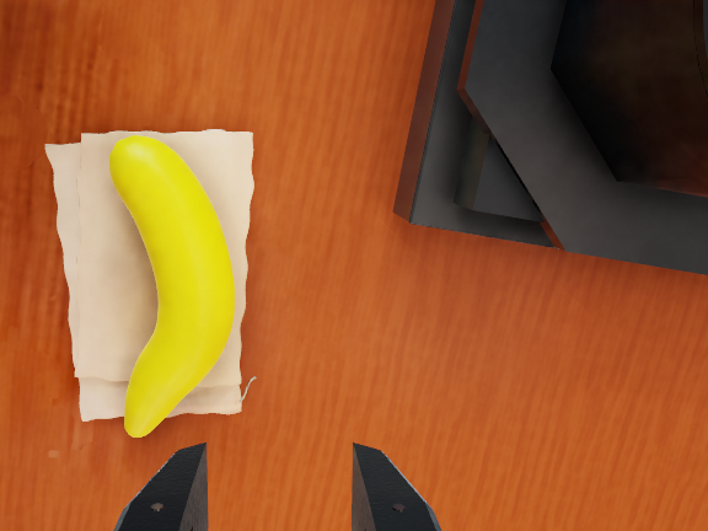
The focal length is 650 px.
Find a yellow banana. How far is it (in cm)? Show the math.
Location: (175, 343)
Edge pixels: (167, 146), (182, 399)
Apparent size = sqrt((182 - 167)**2 + (399 - 146)**2) = 253 px
Physical size ~ 9.7 cm
Distance = focal length * physical size / apparent size = 650 * 9.7 / 253 = 24.9 cm
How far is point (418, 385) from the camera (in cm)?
28.6
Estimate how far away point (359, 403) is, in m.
0.29
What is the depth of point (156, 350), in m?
0.25
